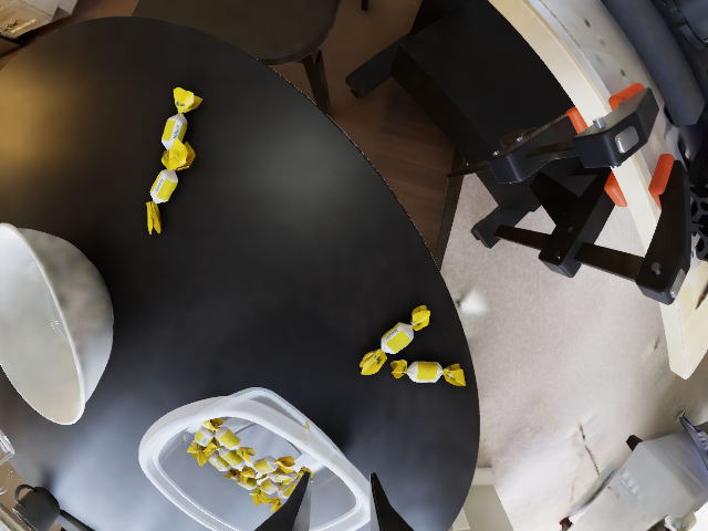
1. Distance of point (87, 290) relative to the yellow wrapped candy @ (207, 436)?
Options: 6.1 inches | 3.9 inches | 2.4 inches
6.1 inches
2. Distance of point (210, 108) relative to point (222, 321)?
Options: 6.0 inches | 3.6 inches
6.0 inches
3. Distance of point (299, 51) relative to point (115, 160)?
Options: 14.3 inches | 6.7 inches
14.3 inches
4. Distance of point (608, 125) relative to point (301, 398)?
Options: 10.3 inches | 15.5 inches
10.3 inches
5. In this picture, how far from the camera is the yellow wrapped candy @ (207, 436)?
Options: 48.7 inches | 27.3 inches | 8.6 inches | 15.4 inches
8.6 inches
6. Point (115, 160) or point (87, 290), farther from camera?
Options: point (87, 290) | point (115, 160)
point (115, 160)
7. Which is further off, point (210, 108) or point (222, 321)?
Options: point (210, 108) | point (222, 321)
point (222, 321)
8. Point (299, 51) — depth?
Options: 5.1 inches | 29.1 inches | 16.3 inches | 9.1 inches
16.3 inches
